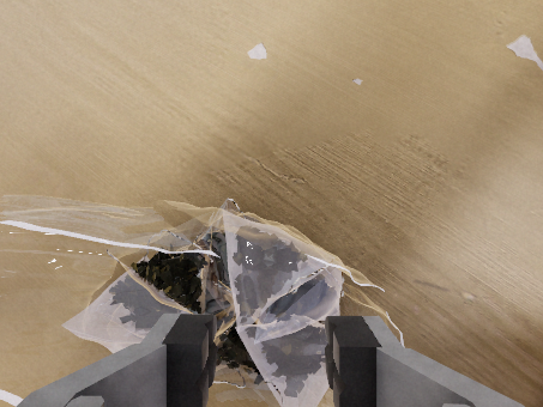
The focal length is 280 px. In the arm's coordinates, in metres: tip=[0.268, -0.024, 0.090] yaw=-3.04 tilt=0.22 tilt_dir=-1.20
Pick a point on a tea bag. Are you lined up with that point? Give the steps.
Tea bag: at (303, 382)
Going straight down, the gripper lands at: (277, 298)
Error right in the image ≈ 0.012 m
Error up in the image ≈ -0.034 m
Image right, in the arm's axes = (cos(yaw), sin(yaw)) = (cos(-3.04), sin(-3.04)) = (-0.995, -0.101)
Image up, in the arm's axes = (-sin(yaw), cos(yaw)) = (0.101, -0.995)
Move = error right × image right + error up × image up = 0.012 × (-0.995, -0.101) + (-0.034) × (0.101, -0.995) = (-0.015, 0.033) m
New position = tip + move = (0.268, -0.024) + (-0.015, 0.033) = (0.253, 0.009) m
Length of the move = √((-0.015)² + 0.033²) = 0.036 m
Lined up (within 0.02 m)? 0.036 ≥ 0.02, so no
